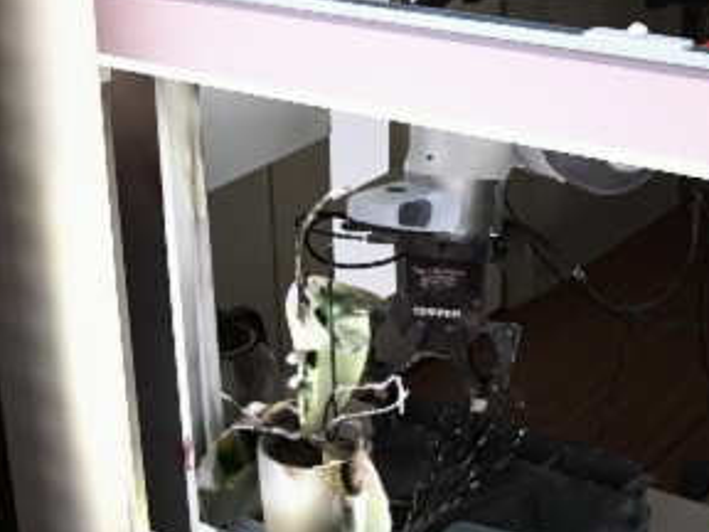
1. Judging from the image, how far is the point at (262, 444) from the orchid at (326, 331)?
0.09 metres
2. For this image, determine the depth of the orchid at (326, 331).
1.24 metres
3. How much distance separates the camera from the point at (459, 240)?
1.44 metres
4. please estimate depth for the point at (146, 518)
1.24 metres
